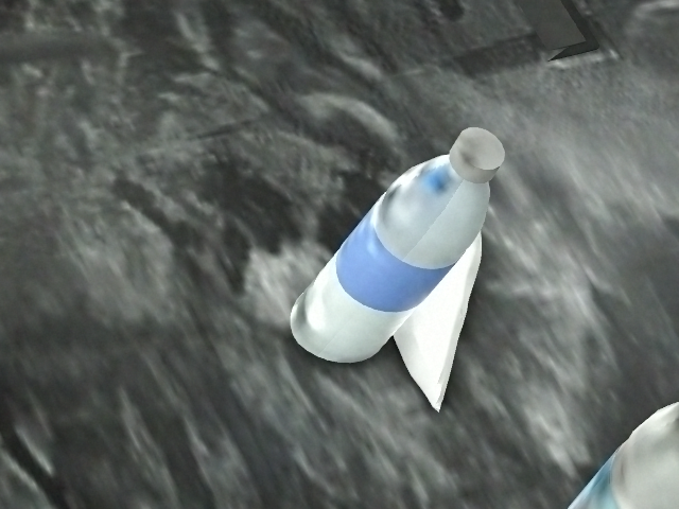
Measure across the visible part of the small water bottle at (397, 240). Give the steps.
Actual span ≈ 6.0 cm
Opposite edges: (366, 215), (443, 277)
Span in the image = √((443 - 366)² + (277 - 215)²) = 99 px
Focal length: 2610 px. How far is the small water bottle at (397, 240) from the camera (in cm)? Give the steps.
Distance from the camera = focal length · actual span / span in the image = 2610 · 6.0 / 99 = 158.2 cm
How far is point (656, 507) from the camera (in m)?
1.425
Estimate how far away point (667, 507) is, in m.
1.421
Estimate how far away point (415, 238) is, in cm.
152.6
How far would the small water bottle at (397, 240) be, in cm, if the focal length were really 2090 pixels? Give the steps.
Distance from the camera = focal length · actual span / span in the image = 2090 · 6.0 / 99 = 126.7 cm
